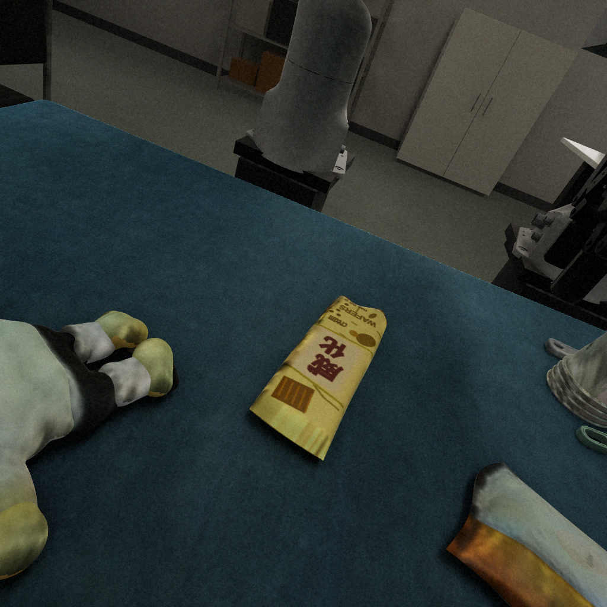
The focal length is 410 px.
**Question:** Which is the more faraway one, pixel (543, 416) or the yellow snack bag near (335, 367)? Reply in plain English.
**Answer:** I think pixel (543, 416).

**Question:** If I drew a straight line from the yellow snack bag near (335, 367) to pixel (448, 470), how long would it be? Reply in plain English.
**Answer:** Roughly 11.5 cm.

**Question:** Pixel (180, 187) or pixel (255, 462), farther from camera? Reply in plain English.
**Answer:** My answer is pixel (180, 187).

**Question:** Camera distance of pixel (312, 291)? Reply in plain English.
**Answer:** 43.9 cm.

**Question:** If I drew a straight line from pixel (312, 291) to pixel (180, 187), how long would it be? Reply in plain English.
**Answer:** About 23.3 cm, straight-line.

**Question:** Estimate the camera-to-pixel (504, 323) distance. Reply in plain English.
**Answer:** Approximately 51.7 cm.

